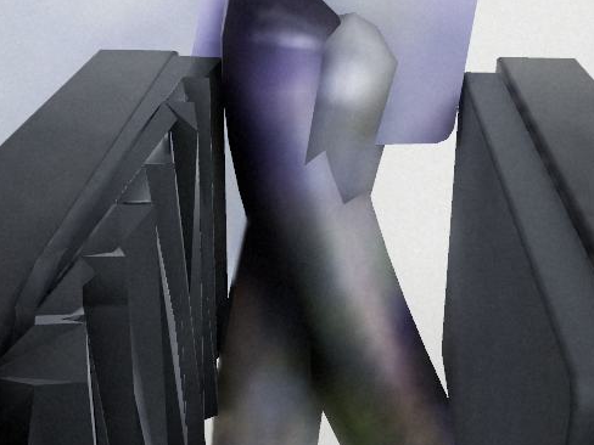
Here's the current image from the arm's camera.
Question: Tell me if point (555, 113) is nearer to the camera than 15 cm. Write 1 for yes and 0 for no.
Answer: 1

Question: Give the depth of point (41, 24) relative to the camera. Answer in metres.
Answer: 0.171 m.

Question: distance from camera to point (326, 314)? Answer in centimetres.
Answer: 7.8 cm.

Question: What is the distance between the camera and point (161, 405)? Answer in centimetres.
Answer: 5.7 cm.

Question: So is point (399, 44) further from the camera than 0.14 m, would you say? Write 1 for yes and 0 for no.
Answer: 0

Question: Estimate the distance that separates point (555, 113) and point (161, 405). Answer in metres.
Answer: 0.032 m.

